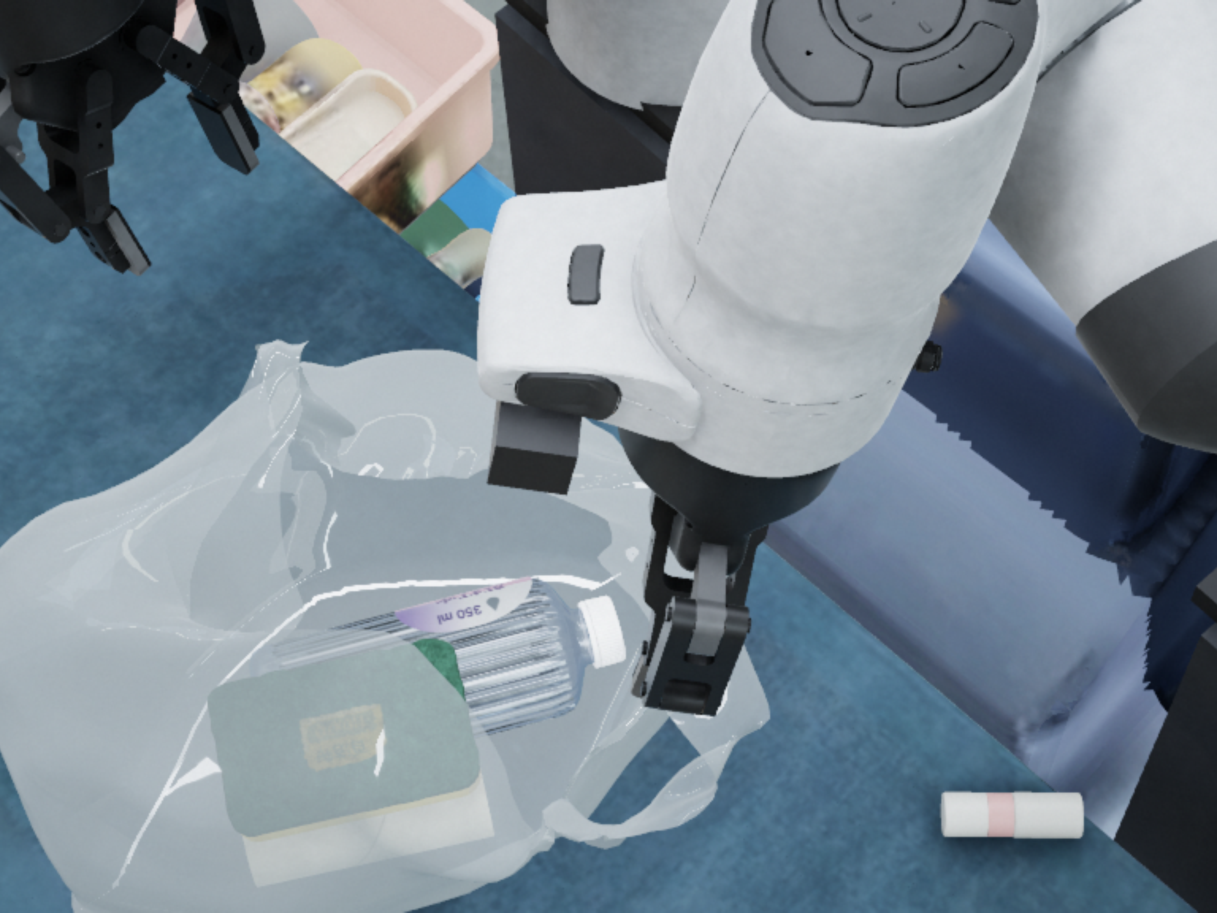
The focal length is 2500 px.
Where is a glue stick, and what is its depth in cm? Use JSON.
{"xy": [983, 809], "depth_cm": 109.6}
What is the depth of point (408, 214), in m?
1.745
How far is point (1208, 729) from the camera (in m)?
1.207
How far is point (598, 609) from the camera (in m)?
1.131
